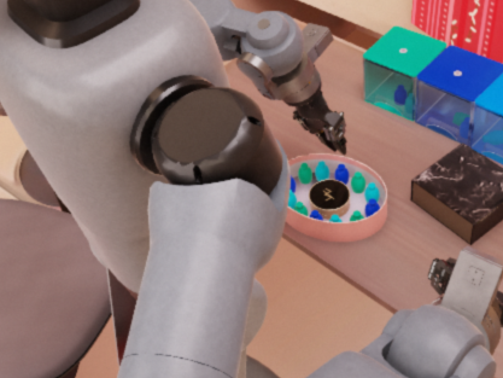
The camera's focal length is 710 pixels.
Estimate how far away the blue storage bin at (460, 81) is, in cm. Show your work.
True size ~ 16.6 cm
Edge pixels: (433, 130), (471, 52)
Size in pixels = sqrt((471 - 433)**2 + (130 - 52)**2) = 87 px
Depth = focal length * true size / size in pixels = 710 * 16.6 / 87 = 135.5 cm
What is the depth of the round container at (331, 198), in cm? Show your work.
True size ~ 7.0 cm
Edge pixels: (310, 201), (349, 196)
Size in pixels = sqrt((349 - 310)**2 + (201 - 196)**2) = 39 px
Depth = focal length * true size / size in pixels = 710 * 7.0 / 39 = 127.4 cm
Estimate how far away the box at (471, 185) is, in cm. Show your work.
True size ~ 14.1 cm
Edge pixels: (443, 224), (490, 160)
Size in pixels = sqrt((490 - 443)**2 + (224 - 160)**2) = 79 px
Depth = focal length * true size / size in pixels = 710 * 14.1 / 79 = 126.7 cm
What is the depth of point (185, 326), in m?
0.510
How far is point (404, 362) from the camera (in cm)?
63.9
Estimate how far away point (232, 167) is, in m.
0.572
